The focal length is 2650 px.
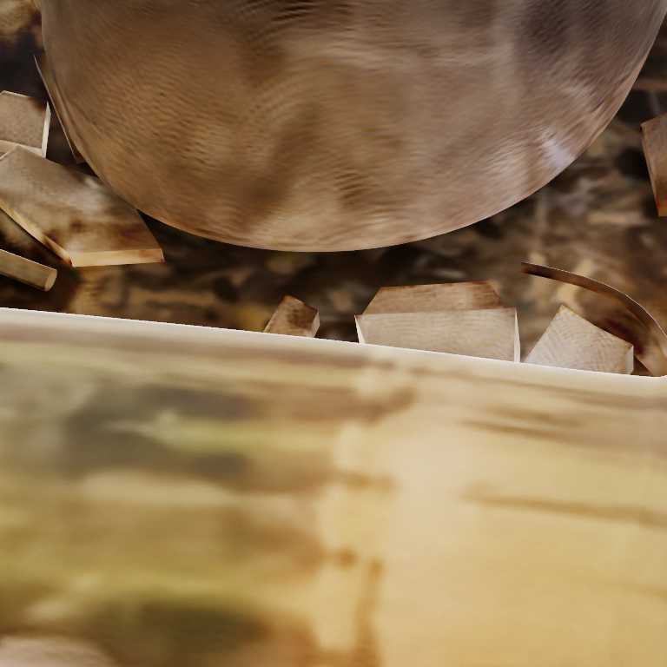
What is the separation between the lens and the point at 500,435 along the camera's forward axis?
1.547 feet

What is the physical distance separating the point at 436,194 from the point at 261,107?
4.9cm

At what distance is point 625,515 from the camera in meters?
0.457

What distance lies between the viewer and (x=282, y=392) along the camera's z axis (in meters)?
0.483

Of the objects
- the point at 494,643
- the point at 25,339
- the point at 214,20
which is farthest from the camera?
the point at 214,20

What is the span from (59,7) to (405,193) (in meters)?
0.091

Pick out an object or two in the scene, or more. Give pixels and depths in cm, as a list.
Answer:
- short stick [38,276]: 64.0 cm

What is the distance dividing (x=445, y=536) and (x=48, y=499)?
0.073m

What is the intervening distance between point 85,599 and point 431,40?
15.8 centimetres

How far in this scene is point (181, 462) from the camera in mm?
475

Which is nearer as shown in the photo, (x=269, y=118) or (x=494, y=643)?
(x=494, y=643)

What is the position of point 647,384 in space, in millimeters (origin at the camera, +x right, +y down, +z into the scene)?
(58, 9, 487)

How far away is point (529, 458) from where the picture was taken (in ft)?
1.533

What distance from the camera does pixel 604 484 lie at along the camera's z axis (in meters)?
0.462

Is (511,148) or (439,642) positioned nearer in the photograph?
(439,642)

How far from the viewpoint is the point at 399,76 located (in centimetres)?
57.0

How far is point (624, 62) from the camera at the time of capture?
613 millimetres

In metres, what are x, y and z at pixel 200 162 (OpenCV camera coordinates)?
(-0.030, -0.039, 0.601)
